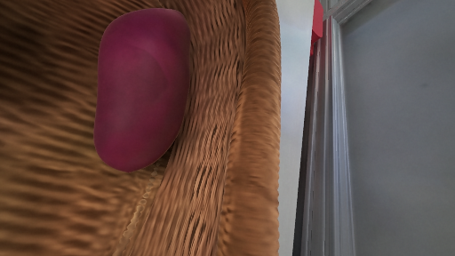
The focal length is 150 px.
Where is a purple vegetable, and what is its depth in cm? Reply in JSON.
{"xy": [151, 100], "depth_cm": 6.6}
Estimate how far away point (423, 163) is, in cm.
24.4
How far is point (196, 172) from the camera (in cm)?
7.9
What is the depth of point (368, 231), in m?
0.257
